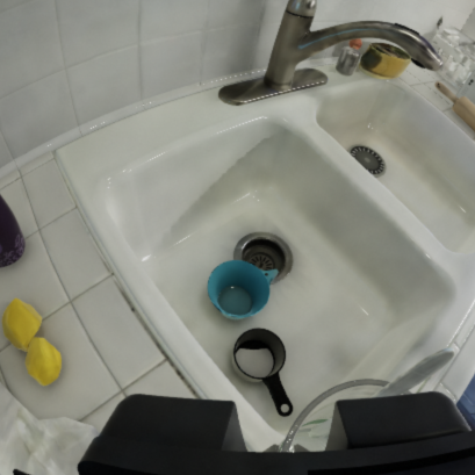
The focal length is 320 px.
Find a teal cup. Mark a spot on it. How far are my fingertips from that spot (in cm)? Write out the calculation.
Where the fingertips would meet: at (285, 450), depth: about 14.0 cm
Teal cup: at (232, 293), depth: about 54.2 cm
Ahead = object depth - fingertip depth = 54.2 - 14.0 = 40.2 cm
Right of the fingertips: about -9.1 cm
Down from the fingertips: about -5.0 cm
Straight-line distance = sqrt(ahead^2 + right^2 + down^2) = sqrt(40.2^2 + (-9.1)^2 + (-5.0)^2) = 41.5 cm
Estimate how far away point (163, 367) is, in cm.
28.0
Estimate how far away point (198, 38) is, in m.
0.395
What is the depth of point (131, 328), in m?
0.288
